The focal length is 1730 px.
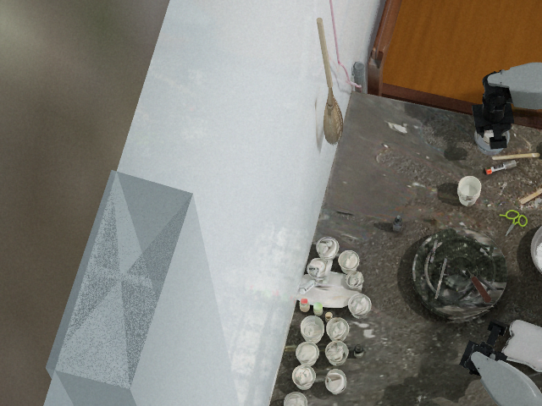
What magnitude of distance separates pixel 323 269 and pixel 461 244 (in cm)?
36.6

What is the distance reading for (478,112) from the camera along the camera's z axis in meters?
4.527

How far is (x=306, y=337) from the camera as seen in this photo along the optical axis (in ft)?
14.515

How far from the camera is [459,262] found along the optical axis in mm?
4463

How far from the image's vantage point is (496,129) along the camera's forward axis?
4.480 metres

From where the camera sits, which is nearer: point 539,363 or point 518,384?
point 518,384

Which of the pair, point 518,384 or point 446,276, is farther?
point 446,276

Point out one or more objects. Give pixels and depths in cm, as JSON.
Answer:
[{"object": "paper cup", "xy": [340, 350], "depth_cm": 440.3}, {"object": "large dark round container", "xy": [447, 296], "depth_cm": 445.2}]

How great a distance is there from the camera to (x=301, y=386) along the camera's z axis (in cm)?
441.7

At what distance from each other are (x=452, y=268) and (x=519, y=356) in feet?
0.926

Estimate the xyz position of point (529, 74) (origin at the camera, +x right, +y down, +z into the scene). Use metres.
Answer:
(0.652, -0.323, 4.359)

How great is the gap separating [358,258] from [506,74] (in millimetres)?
609

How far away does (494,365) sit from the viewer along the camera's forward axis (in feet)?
13.388

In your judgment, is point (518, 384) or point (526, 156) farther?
point (526, 156)

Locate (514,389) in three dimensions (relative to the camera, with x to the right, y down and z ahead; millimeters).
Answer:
(571, 438, 4054)

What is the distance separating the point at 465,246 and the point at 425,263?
0.399ft

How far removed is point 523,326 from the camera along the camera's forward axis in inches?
174.30

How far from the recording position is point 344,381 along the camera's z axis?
438.0 cm
